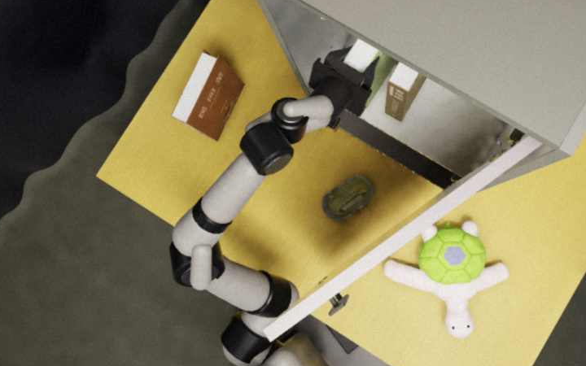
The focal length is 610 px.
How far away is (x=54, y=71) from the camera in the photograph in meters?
2.055

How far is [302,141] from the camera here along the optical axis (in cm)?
158.9

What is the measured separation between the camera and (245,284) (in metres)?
1.142

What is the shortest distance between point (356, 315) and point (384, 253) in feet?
3.066

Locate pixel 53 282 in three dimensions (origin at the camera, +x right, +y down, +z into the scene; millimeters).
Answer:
(-934, 387, 2448)

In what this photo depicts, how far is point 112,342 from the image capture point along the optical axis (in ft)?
7.858

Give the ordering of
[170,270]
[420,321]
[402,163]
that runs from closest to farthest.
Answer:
[402,163]
[420,321]
[170,270]

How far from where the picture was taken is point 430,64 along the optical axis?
2.014 feet

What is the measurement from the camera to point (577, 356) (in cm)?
215.5

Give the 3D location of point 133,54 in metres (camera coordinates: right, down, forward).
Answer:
(-0.632, -0.511, 2.415)

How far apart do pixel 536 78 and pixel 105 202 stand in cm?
210.2

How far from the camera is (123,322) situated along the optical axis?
239.6 cm

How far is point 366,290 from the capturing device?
5.037 ft

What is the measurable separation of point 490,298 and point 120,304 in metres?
1.481

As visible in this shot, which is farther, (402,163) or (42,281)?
(42,281)

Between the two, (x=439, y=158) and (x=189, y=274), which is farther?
(x=439, y=158)

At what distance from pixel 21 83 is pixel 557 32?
179.8 cm
